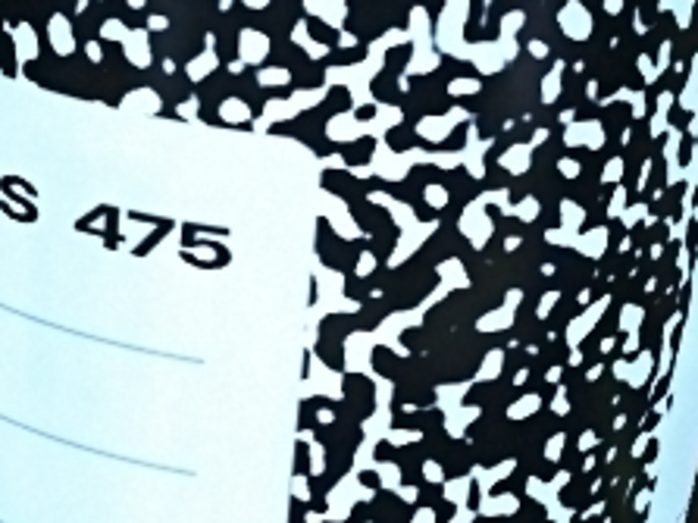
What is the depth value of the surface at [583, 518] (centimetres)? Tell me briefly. Around 28.7 centimetres.
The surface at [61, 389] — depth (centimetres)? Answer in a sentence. It's roughly 27.8 centimetres from the lens.
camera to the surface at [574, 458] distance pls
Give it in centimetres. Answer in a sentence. It's about 28.3 centimetres away.
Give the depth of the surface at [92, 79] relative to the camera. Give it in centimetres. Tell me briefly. Estimated at 26.8 centimetres.
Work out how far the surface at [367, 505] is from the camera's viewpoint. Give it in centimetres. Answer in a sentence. The surface at [367, 505] sits about 27.6 centimetres away.
